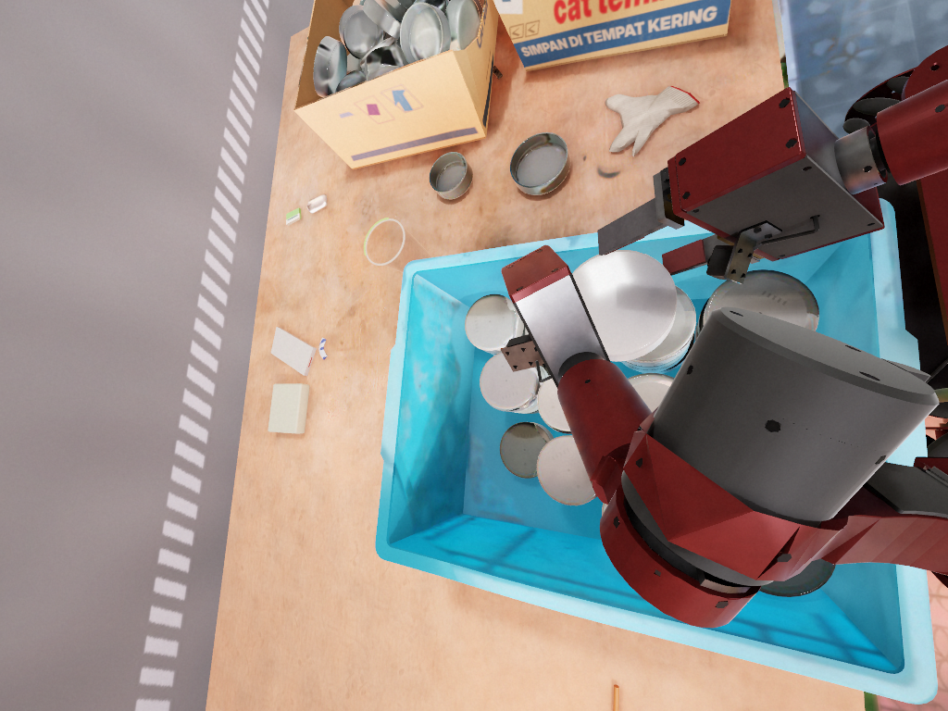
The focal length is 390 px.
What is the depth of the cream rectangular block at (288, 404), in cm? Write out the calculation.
Real span ≈ 12.0 cm
Edge pixels: (286, 433), (291, 383)
Span in the image = sqrt((291 - 286)^2 + (433 - 383)^2) = 50 px
Depth = focal length * real span / span in the image = 390 * 12.0 / 50 = 93.6 cm
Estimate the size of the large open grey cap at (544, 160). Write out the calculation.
Real span ≈ 11.7 cm
Edge pixels: (512, 177), (568, 149)
Span in the image = sqrt((568 - 512)^2 + (177 - 149)^2) = 63 px
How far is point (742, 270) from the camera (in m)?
0.311
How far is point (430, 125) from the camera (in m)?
0.859
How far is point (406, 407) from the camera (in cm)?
58.0
